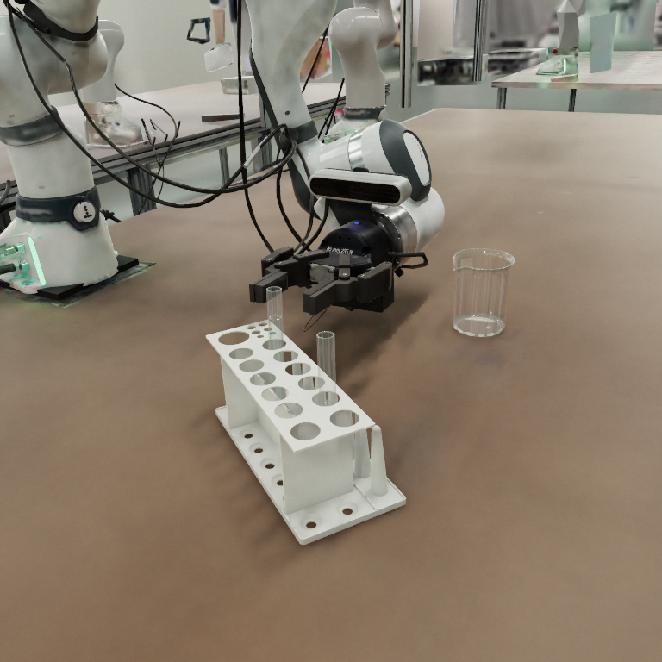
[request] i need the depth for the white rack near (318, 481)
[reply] 55.4cm
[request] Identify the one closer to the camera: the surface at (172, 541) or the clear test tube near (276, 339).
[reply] The surface at (172, 541)
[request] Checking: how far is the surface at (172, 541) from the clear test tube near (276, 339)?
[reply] 20.6cm
